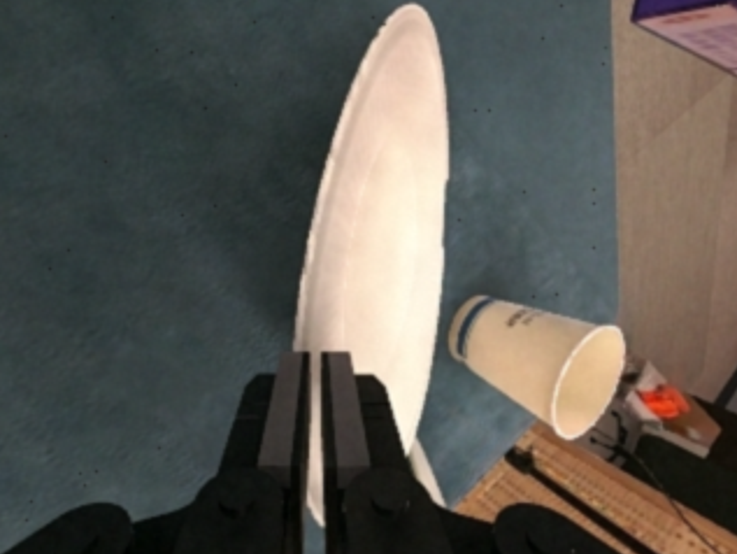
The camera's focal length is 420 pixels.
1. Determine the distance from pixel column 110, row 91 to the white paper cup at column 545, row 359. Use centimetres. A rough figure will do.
approx. 25 cm
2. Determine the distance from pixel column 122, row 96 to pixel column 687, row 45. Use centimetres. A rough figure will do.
approx. 19 cm
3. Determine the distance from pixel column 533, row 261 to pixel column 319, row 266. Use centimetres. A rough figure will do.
approx. 30 cm
